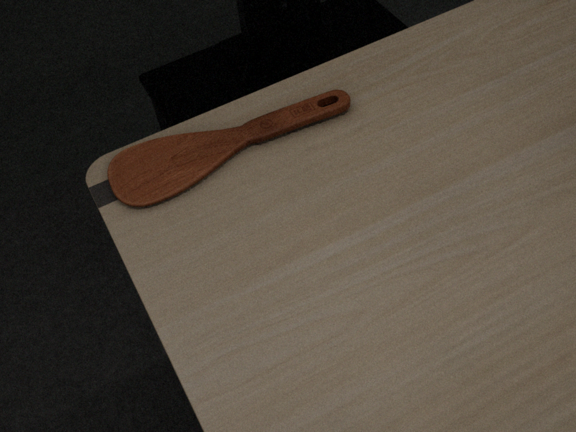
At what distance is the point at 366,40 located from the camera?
53.38 inches

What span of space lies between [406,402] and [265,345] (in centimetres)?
10.0

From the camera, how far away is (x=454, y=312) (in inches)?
18.99

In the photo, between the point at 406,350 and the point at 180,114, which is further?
the point at 180,114

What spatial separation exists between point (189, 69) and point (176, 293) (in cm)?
91.0

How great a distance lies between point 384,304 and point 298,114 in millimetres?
200

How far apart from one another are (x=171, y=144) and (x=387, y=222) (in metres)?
0.201

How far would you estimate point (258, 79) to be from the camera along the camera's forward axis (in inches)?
50.75

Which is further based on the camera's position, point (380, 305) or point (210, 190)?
point (210, 190)

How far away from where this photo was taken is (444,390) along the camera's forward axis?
1.465 feet

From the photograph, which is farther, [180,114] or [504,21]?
[180,114]

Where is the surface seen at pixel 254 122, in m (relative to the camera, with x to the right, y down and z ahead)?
(-0.029, -0.081, 0.614)

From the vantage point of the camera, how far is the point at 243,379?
0.465 meters

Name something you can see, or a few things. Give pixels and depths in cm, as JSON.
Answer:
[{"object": "brown wooden spatula", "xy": [150, 182], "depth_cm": 58.4}]

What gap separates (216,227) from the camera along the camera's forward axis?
1.812 ft

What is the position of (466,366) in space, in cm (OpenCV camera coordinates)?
(11.4, 9.6, 45.5)

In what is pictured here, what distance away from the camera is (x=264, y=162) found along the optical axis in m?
0.594

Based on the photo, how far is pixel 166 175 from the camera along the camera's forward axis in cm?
58.7
